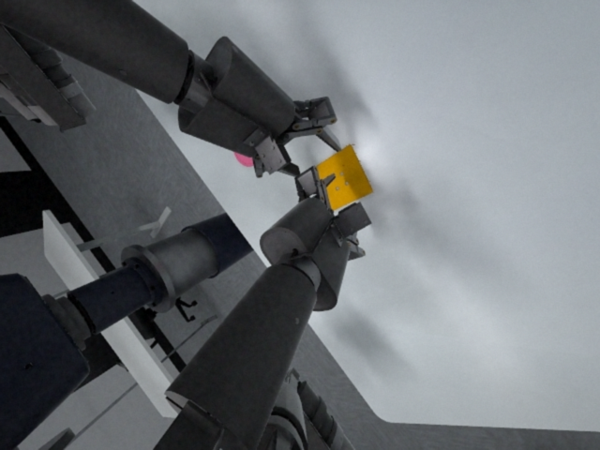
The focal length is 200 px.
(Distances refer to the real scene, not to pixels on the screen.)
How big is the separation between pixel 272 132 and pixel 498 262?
0.388 m

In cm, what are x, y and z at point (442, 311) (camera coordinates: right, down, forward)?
(26.8, 16.3, 37.7)

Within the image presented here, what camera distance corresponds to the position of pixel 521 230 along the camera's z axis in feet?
0.948

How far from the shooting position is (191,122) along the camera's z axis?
0.600 feet

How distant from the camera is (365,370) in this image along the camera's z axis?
1.675 ft

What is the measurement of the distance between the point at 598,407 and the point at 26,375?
0.854 meters

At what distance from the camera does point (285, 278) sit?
13.7 cm

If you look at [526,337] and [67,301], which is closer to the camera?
[526,337]

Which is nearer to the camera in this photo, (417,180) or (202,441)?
(202,441)

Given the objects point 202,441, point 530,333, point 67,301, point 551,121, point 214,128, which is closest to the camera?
point 202,441

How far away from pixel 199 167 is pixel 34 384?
46.7 centimetres

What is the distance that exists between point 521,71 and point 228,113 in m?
0.349

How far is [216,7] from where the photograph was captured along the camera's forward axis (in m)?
0.379

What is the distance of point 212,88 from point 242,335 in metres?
0.184

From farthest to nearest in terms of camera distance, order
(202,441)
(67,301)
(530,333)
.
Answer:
(67,301), (530,333), (202,441)

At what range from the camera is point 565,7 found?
0.215m

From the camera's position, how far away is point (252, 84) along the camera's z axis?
6.60 inches

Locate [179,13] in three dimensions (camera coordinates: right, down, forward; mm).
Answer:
(-251, -440, 416)

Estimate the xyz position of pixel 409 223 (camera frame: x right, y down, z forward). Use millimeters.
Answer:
(192, -2, 352)

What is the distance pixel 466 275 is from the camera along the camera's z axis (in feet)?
1.112

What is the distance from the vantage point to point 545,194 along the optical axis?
267 mm

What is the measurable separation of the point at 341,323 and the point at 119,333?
5.775 ft
